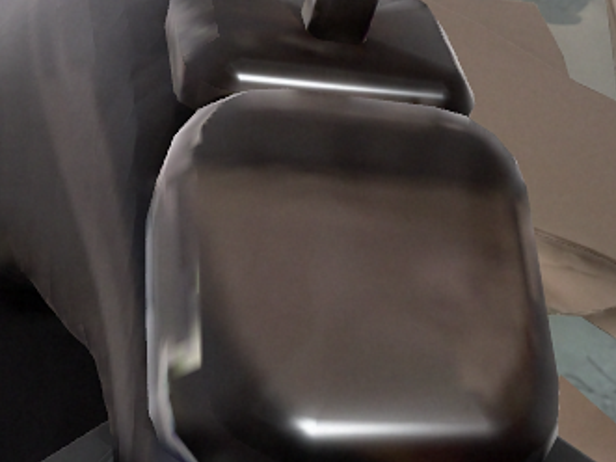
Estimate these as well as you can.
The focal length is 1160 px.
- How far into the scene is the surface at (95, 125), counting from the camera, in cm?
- 13 cm
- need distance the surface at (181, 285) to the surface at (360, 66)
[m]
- 0.03 m
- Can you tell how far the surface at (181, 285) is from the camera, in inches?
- 4 in
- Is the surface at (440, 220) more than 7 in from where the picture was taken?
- no
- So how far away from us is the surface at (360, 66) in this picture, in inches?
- 5 in
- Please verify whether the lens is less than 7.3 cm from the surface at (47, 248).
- no
